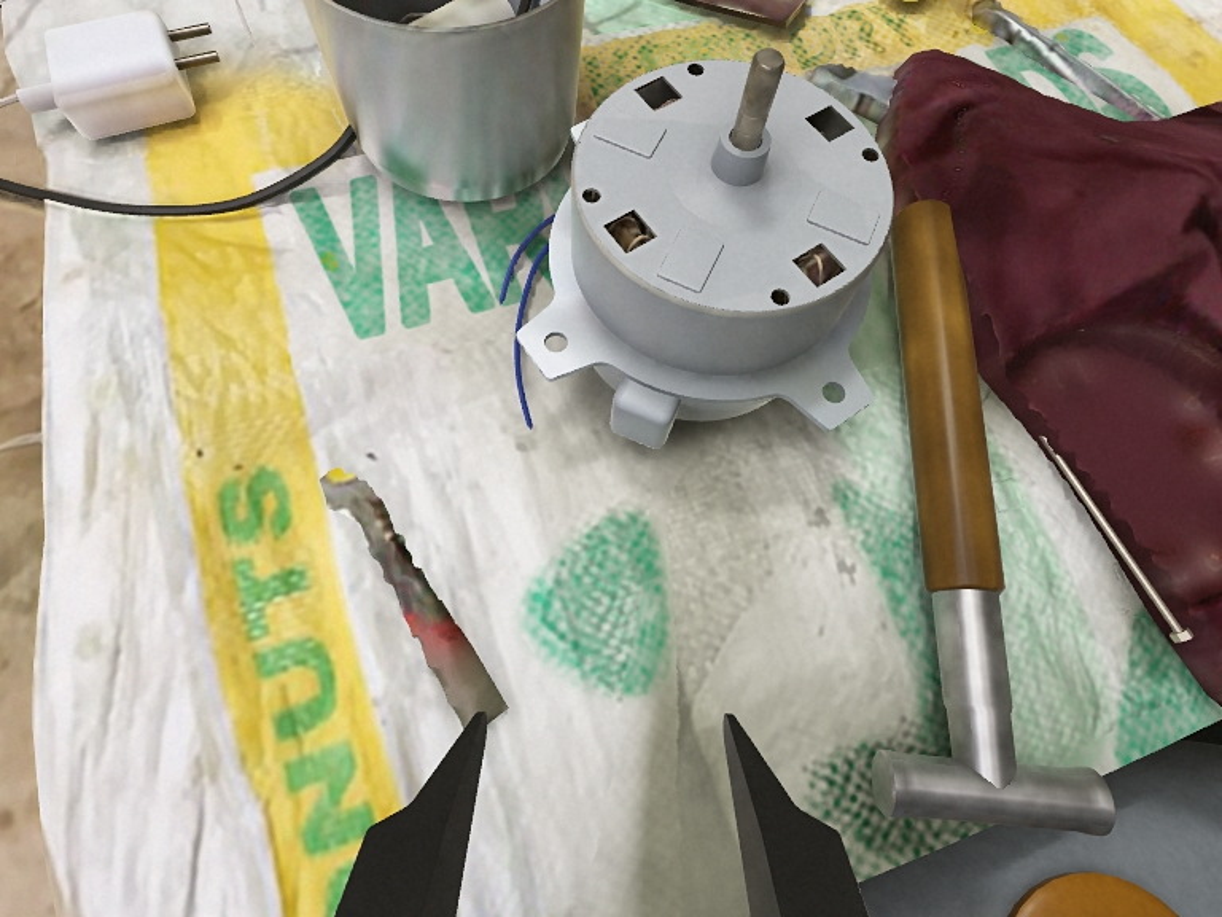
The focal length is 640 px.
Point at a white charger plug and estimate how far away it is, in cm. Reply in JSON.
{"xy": [145, 85], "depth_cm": 27.5}
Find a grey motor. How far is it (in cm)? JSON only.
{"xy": [750, 249], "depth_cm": 19.1}
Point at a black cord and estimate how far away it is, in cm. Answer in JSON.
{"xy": [258, 199], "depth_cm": 28.0}
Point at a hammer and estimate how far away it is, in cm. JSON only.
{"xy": [922, 236], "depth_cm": 26.9}
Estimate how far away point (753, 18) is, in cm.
34.3
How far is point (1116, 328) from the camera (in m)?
0.261
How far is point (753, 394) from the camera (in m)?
0.216
